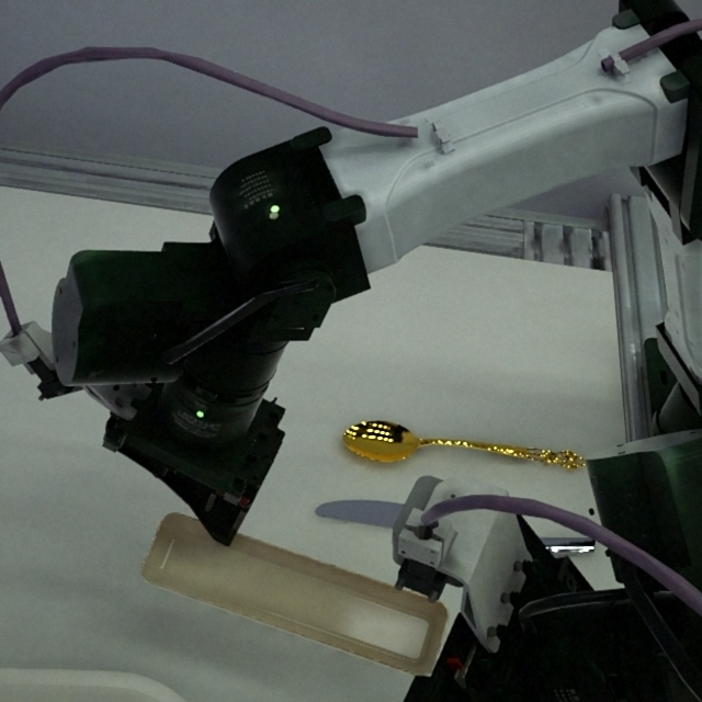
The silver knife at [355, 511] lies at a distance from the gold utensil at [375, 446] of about 0.066 meters.
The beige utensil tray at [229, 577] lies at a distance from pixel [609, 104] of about 0.394 meters.
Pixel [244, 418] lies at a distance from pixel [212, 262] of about 0.105 meters.
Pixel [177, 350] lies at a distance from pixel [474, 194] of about 0.171 meters.
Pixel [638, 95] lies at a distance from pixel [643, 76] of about 0.012 meters.
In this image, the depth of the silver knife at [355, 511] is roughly 0.876 meters.
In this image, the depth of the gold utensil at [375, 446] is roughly 0.917 meters.
